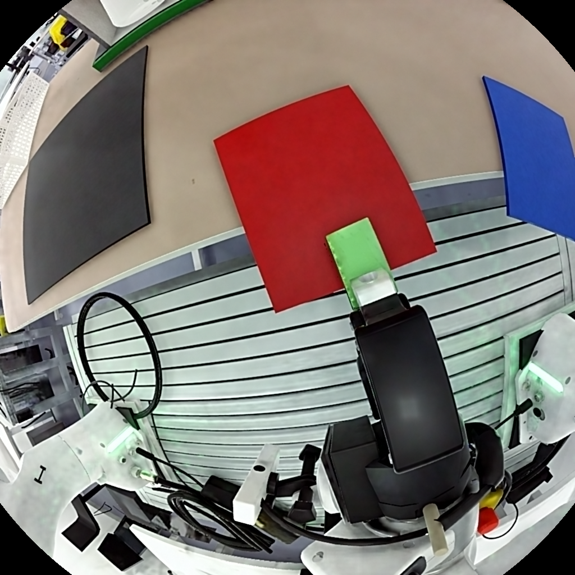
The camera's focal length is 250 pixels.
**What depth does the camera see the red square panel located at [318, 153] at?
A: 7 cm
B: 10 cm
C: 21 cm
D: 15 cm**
D: 15 cm

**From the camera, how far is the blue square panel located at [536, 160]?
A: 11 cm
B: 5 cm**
A: 11 cm

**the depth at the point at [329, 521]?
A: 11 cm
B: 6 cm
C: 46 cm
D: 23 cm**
D: 23 cm

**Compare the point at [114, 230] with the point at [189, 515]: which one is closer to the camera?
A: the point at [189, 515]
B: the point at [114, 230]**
B: the point at [114, 230]

